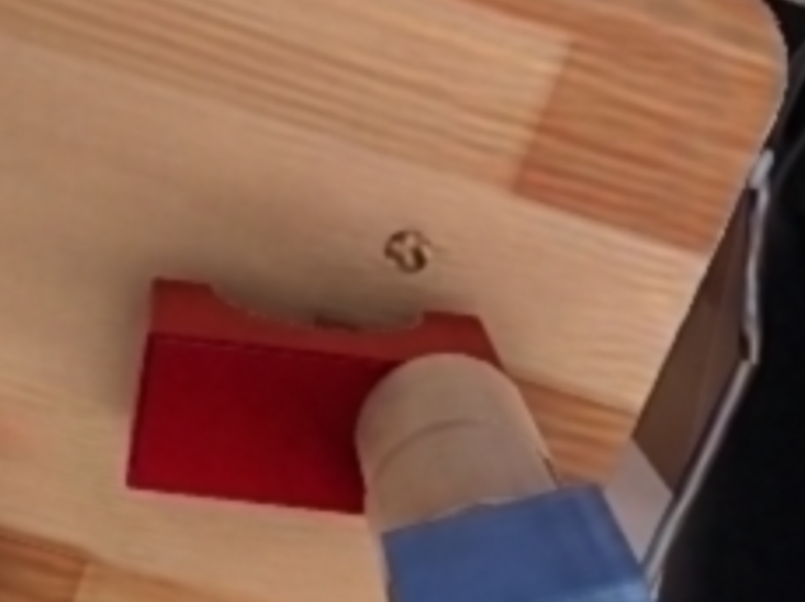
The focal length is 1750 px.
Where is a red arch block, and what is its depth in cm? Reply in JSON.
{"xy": [274, 390], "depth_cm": 29.2}
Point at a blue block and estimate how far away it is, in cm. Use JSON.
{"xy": [558, 561], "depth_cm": 21.5}
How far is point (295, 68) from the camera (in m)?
0.305
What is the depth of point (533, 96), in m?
0.307
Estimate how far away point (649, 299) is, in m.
0.320
